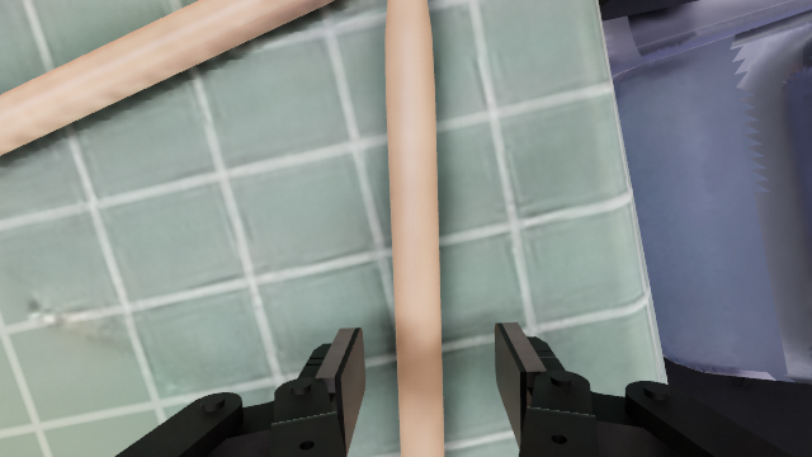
Getting the TCP in line with the wooden drumstick seen at (414, 251) takes 0.5 cm left and 3.4 cm up.
Along the gripper's pointing direction, the wooden drumstick seen at (414, 251) lies ahead of the fingertips by 0.7 cm.
In the gripper's frame, the spot at pixel (314, 53)'s up/down displacement from the approach line is 9.7 cm up.
